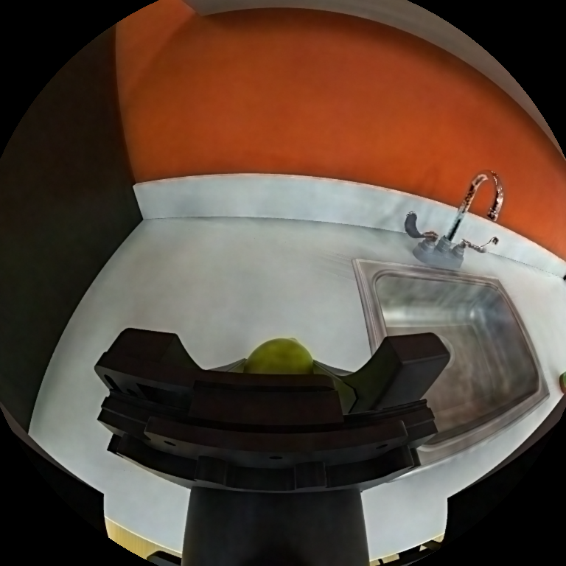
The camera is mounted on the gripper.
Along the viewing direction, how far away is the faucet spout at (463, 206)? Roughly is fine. Roughly 30 cm
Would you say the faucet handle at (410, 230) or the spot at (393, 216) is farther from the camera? The spot at (393, 216)
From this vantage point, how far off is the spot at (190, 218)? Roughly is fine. Roughly 47 cm
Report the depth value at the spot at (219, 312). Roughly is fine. Roughly 29 cm
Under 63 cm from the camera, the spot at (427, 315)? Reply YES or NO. YES
